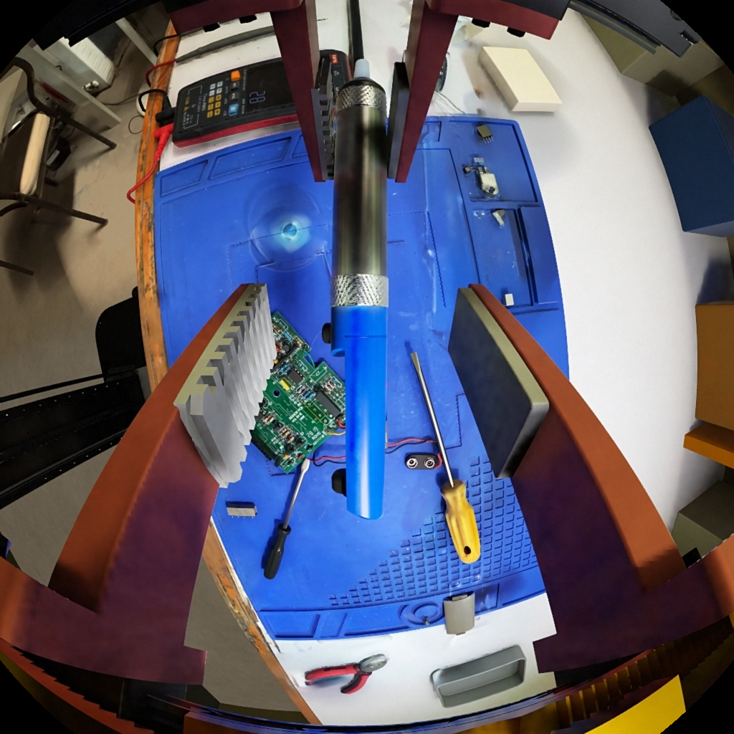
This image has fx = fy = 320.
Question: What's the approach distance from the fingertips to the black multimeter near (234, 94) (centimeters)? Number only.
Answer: 19.0

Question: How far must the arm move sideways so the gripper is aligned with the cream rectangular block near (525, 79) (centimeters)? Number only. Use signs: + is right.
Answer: 14.3

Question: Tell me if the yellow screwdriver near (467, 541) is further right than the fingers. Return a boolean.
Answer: True

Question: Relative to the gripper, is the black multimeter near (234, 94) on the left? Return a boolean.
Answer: True

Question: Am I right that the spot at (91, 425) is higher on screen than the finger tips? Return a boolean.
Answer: False

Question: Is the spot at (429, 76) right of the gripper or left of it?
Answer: right

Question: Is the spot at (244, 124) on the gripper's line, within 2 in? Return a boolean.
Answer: False

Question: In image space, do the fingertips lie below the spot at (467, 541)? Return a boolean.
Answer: False

